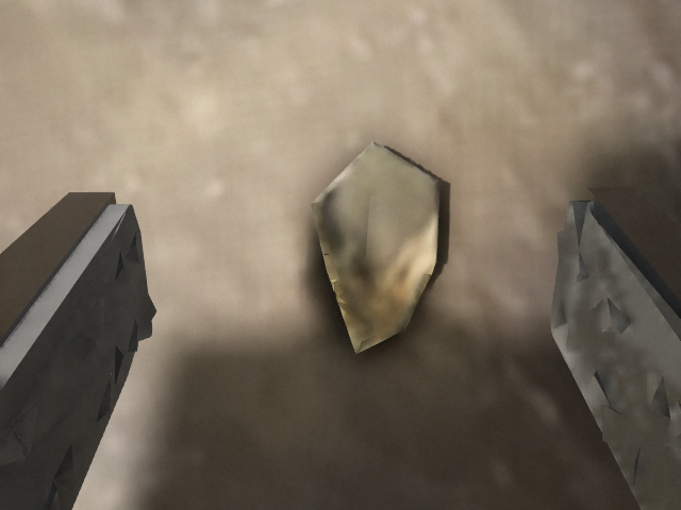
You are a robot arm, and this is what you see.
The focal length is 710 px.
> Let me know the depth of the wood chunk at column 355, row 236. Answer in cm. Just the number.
11.8
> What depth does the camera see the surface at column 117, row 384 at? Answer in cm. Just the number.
6.1
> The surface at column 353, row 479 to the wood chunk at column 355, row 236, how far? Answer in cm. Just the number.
4.3
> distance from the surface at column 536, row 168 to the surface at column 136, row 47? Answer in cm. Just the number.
7.8
